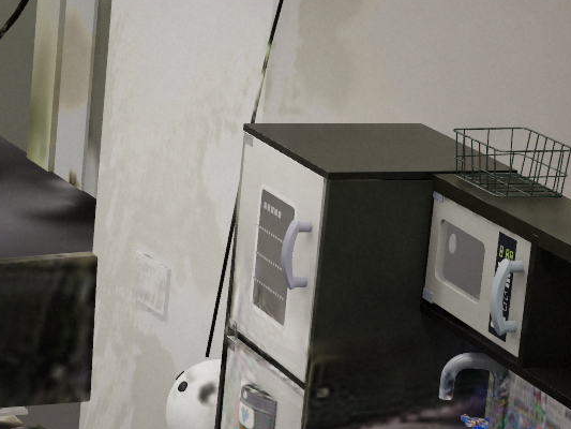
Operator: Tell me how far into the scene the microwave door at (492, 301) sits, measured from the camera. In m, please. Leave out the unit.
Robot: 3.05
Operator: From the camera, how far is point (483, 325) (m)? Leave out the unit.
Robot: 3.15
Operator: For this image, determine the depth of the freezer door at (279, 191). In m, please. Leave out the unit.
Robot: 3.36
